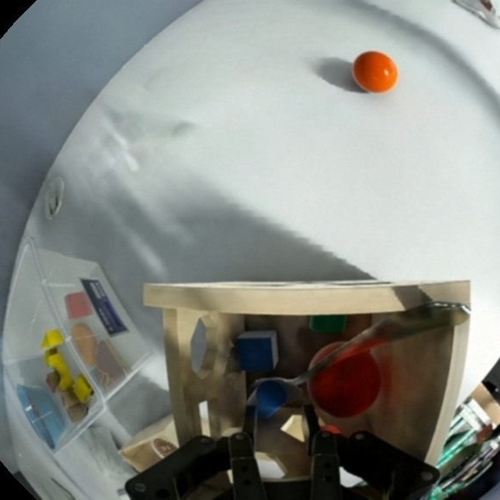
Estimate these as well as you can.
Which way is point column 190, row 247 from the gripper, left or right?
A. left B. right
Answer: A
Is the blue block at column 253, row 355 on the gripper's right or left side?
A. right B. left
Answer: B
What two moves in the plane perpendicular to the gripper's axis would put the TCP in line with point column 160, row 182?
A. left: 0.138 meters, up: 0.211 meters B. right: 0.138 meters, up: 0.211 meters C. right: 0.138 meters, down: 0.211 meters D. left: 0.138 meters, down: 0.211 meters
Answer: A
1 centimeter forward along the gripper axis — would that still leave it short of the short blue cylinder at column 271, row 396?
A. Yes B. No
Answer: A
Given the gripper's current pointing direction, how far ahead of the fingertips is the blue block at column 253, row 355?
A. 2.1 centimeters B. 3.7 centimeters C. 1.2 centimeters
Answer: B
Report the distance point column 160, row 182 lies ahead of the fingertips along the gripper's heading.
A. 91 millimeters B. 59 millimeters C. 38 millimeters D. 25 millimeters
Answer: A
